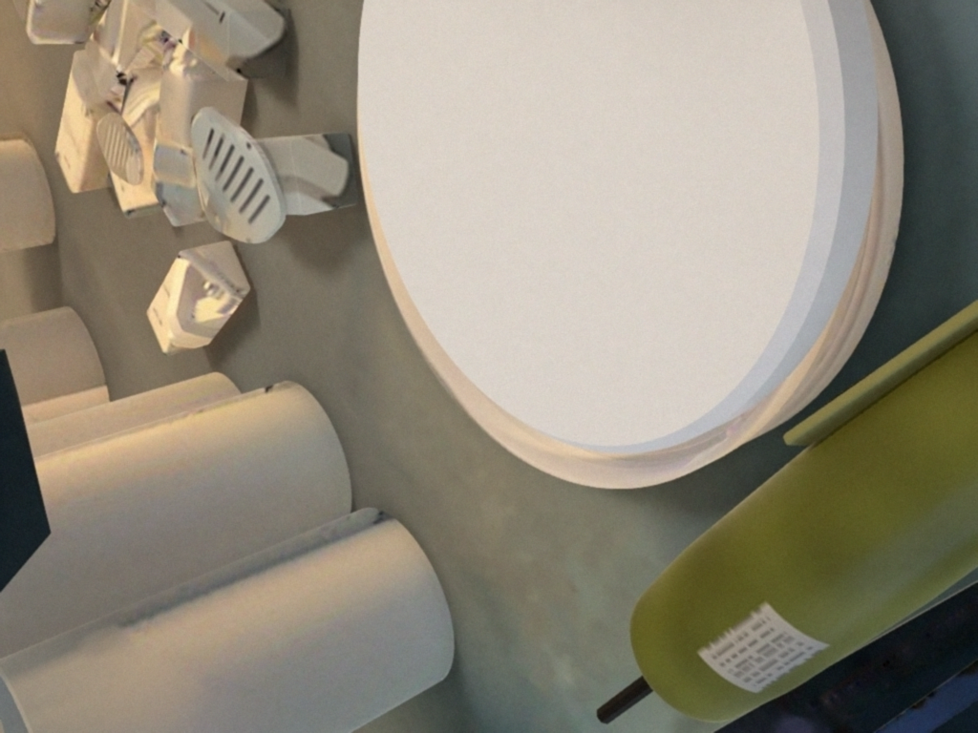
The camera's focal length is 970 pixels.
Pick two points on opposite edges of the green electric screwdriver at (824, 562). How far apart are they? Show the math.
Real size ≈ 4.2 cm
Edges: (767, 480), (876, 636)
Size in the image = sqrt((876 - 767)^2 + (636 - 480)^2) = 190 px
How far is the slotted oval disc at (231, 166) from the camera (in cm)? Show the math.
Real size ≈ 5.8 cm
Edges: (211, 106), (257, 243)
Size in the image = sqrt((257 - 211)^2 + (243 - 106)^2) = 145 px
Depth = focal length * real size / size in the image = 970 * 5.8 / 145 = 38.8 cm
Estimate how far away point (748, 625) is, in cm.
23.2
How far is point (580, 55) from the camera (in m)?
0.228
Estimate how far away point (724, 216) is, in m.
0.209
